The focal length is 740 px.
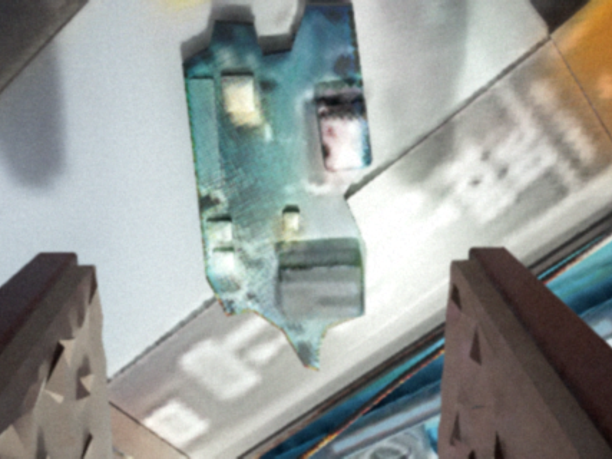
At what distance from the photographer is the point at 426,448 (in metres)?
0.123

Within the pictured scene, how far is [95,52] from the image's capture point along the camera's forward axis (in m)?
0.076

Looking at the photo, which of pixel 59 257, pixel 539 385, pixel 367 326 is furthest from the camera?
pixel 367 326

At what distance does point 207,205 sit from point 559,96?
4.1 centimetres

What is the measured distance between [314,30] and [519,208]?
0.033m

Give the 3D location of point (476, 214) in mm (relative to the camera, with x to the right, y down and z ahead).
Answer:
(20, -2, 88)

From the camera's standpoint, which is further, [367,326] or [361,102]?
[367,326]

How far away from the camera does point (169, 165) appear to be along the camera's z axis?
0.277 feet

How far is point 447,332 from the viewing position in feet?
0.227

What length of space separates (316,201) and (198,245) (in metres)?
0.016

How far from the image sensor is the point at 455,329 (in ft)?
0.212

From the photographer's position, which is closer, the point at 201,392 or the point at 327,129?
the point at 327,129

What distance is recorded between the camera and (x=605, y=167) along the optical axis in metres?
0.085

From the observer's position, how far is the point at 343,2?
0.074 metres

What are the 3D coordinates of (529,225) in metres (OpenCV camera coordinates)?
(0.027, 0.000, 0.091)

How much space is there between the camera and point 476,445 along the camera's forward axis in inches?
2.36
